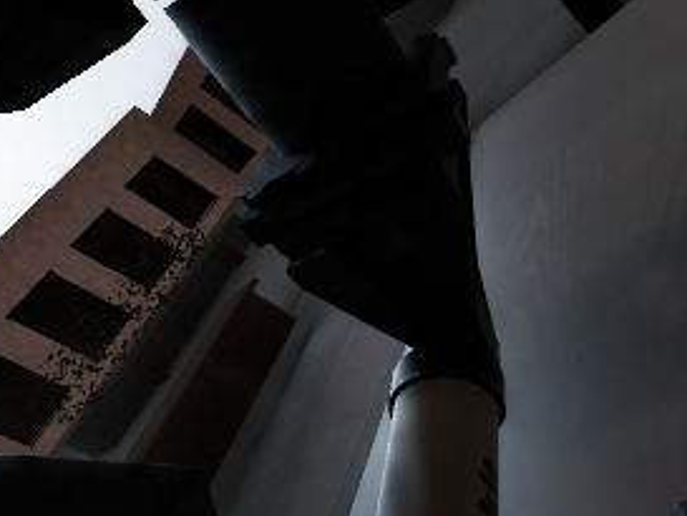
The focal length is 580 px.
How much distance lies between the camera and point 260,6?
0.17 meters

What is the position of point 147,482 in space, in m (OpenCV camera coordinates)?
(-0.015, 0.018, 0.052)

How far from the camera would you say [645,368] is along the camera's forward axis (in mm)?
238

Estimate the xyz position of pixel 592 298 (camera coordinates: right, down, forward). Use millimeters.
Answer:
(142, 23, 302)

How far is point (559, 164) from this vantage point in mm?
437

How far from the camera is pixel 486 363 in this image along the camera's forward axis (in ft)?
0.60

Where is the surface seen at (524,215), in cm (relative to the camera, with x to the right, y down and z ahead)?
(14.6, -3.3, 43.7)

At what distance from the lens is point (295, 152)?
202 mm

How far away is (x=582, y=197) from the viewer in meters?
0.38

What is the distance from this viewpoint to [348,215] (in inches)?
7.25

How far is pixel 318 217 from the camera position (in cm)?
18.7

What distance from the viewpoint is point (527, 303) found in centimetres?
35.8
